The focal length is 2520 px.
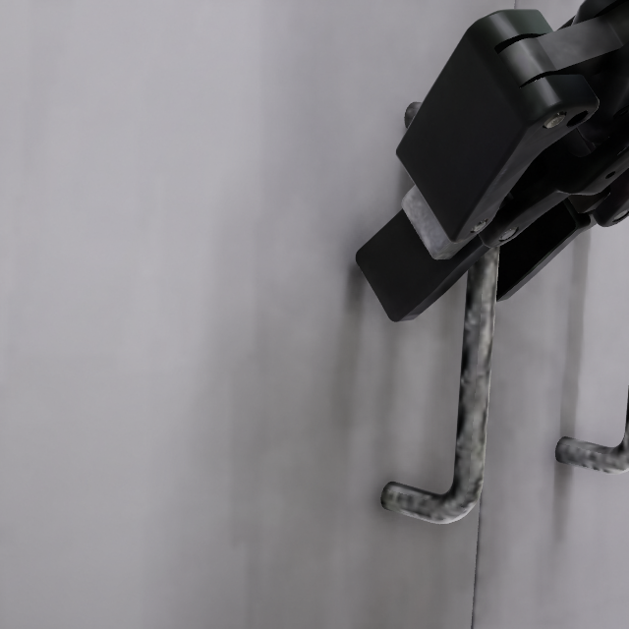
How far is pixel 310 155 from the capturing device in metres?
0.623

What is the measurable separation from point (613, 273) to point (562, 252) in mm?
28

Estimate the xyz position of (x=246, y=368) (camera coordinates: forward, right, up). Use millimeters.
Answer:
(618, -17, -13)

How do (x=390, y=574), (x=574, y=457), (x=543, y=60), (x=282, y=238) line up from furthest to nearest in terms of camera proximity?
(x=574, y=457)
(x=390, y=574)
(x=282, y=238)
(x=543, y=60)

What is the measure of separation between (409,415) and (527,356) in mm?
54

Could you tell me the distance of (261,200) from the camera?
61.2 cm

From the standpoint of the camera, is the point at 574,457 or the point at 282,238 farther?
the point at 574,457

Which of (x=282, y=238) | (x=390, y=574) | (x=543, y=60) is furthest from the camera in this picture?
(x=390, y=574)

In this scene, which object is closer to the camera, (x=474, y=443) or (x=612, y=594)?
(x=474, y=443)

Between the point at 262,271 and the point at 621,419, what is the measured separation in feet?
0.579

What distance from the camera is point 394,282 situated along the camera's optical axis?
2.075 ft

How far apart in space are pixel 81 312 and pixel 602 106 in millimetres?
128

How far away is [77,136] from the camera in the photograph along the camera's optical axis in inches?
22.08

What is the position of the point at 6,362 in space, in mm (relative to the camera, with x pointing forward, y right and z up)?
(556, -68, -11)

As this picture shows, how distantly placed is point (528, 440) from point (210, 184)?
0.532ft

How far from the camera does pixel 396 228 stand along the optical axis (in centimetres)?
63.0

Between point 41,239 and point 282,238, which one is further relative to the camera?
point 282,238

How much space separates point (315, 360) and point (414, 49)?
0.275ft

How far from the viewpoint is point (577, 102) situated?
1.802 ft

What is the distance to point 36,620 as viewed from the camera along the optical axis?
1.895 feet

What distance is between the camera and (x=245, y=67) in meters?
0.599

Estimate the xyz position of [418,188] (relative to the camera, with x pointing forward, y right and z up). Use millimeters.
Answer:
(592, 24, 30)

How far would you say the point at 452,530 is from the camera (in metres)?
0.696
